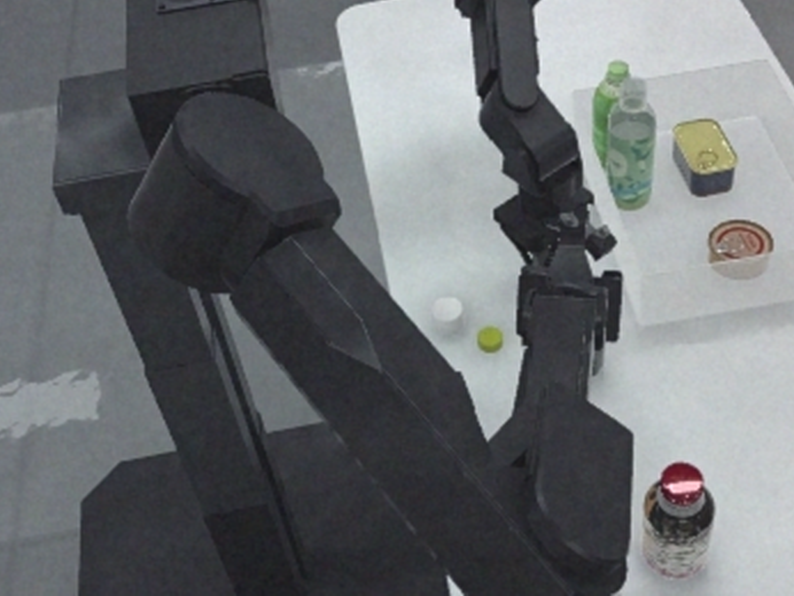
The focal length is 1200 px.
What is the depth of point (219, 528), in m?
1.48
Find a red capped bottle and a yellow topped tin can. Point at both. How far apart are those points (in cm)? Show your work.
Red capped bottle: at (684, 553), depth ≈ 111.9 cm
Yellow topped tin can: at (705, 140), depth ≈ 152.3 cm
Gap in the image plane ≈ 44.0 cm
Depth gap = 152.3 - 111.9 = 40.4 cm
Total distance = √(gap in the image plane² + depth gap²) = √(44.0² + 40.4²) = 59.7 cm
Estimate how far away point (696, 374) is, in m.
1.33
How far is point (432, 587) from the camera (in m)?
1.75
